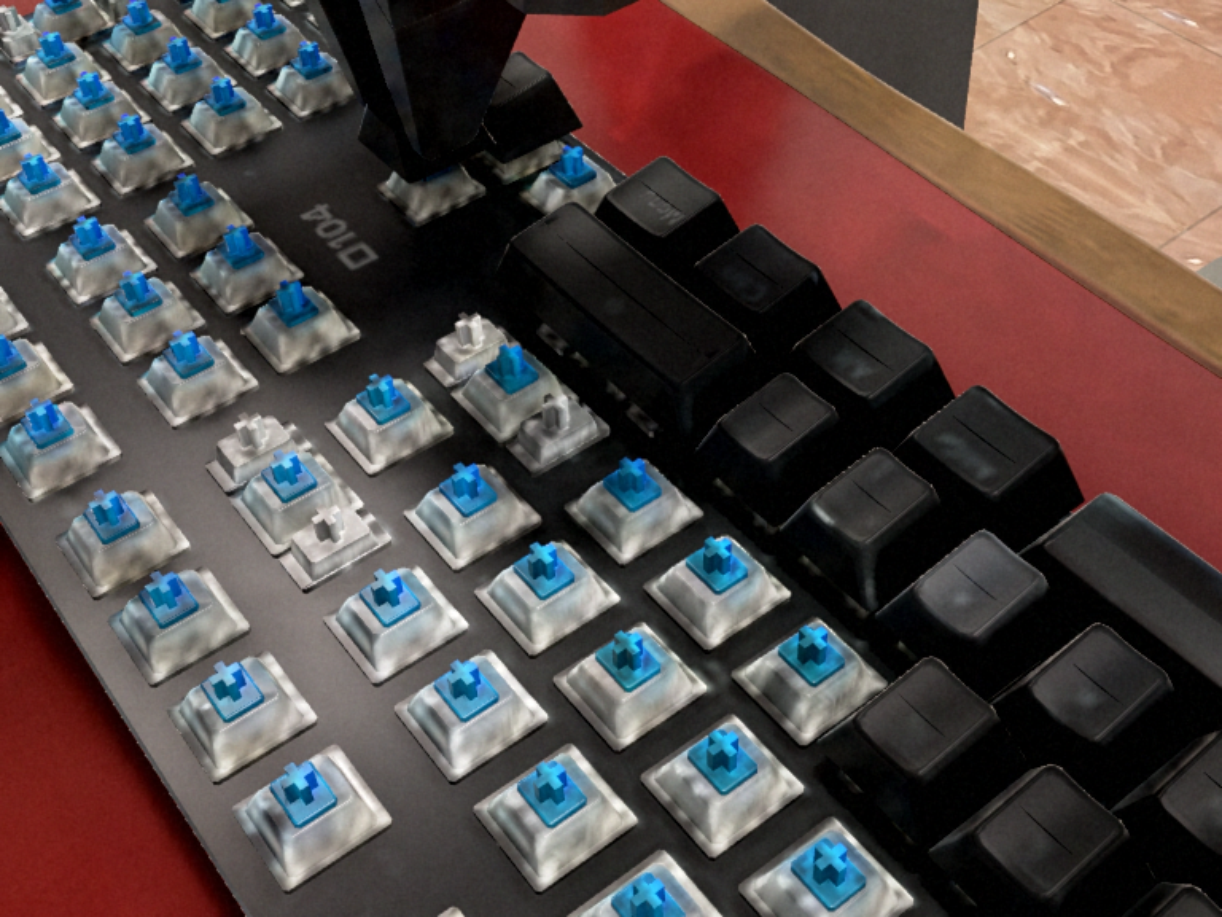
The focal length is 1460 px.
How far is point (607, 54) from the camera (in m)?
0.320
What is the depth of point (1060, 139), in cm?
157.1
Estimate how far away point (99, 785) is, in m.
0.211
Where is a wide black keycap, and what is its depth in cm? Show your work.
Pixel: (649, 308)
Endpoints: (591, 364), (669, 277)
Size in the image = sqrt((669 - 591)^2 + (364 - 277)^2) = 117 px
Actual size: about 1.8 cm
Distance = focal length * actual size / size in the image = 1460 * 1.8 / 117 = 22.5 cm
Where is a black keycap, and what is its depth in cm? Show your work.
Pixel: (885, 522)
Endpoints: (822, 572), (930, 484)
Size in the image = sqrt((930 - 822)^2 + (572 - 484)^2) = 139 px
Actual size: about 1.9 cm
Distance = focal length * actual size / size in the image = 1460 * 1.9 / 139 = 20.0 cm
